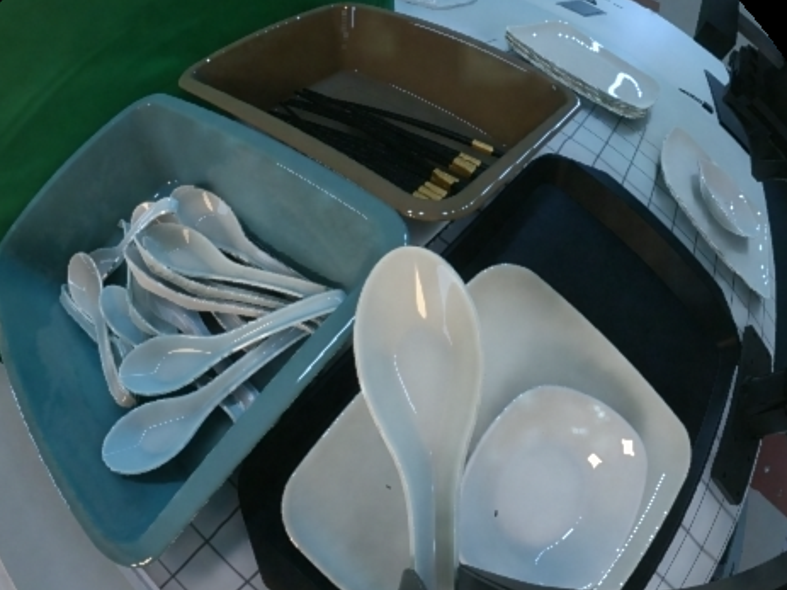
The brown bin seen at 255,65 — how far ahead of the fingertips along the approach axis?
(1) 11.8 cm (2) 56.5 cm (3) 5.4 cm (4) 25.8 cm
4
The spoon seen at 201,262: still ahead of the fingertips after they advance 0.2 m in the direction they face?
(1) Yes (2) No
2
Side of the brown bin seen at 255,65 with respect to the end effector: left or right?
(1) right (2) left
2
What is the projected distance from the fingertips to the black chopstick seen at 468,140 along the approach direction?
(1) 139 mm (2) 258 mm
2
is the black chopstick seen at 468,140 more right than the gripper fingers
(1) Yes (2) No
1
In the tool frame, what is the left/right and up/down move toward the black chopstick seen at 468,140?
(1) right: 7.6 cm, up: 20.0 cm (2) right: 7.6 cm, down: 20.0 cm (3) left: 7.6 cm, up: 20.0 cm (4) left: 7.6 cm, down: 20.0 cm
1
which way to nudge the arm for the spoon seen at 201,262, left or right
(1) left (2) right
1
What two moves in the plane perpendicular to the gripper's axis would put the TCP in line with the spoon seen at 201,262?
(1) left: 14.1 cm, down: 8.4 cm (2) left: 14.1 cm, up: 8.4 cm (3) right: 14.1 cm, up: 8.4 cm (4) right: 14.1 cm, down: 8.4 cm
2
